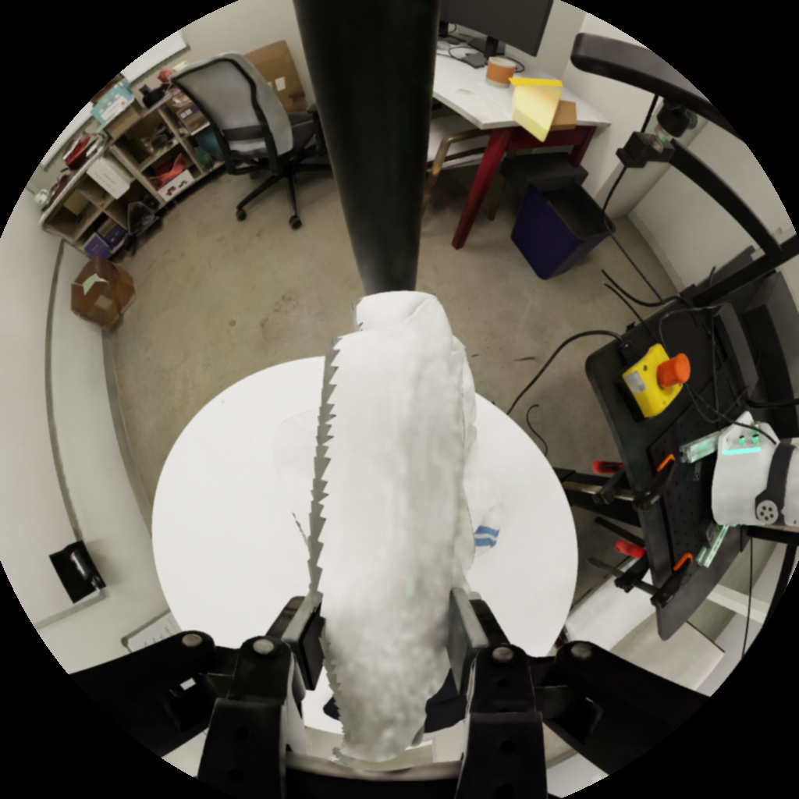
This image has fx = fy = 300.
what move, relative to the hand itself, reaches the emergency stop button near (644, 370)
To get to the emergency stop button near (644, 370): 31.5 cm to the right, 13.6 cm up and 18.0 cm forward.

Current distance from fingertips to point (502, 422)?
41.9 cm from the fingertips.

I need the offset from my fingertips to point (498, 463) along my own left/right, up/down and forward/back axes.
You'd move 16.6 cm to the right, 1.5 cm up and 37.1 cm forward.

In this picture, point (321, 385) is left of the gripper or right?
That's left.

fingertips to point (321, 385), forward component along the approach axis only?
Roughly 37.5 cm ahead of the tips.

